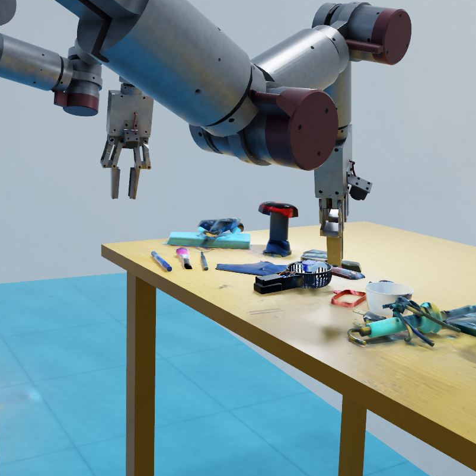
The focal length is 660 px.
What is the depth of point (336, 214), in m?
0.999
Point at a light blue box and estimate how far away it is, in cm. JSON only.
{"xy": [174, 238], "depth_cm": 134.0}
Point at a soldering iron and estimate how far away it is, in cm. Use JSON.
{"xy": [373, 328], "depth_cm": 80.8}
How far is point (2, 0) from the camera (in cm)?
65.2
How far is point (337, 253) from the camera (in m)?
1.001
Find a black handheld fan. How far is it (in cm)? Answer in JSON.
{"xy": [268, 284], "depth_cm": 101.5}
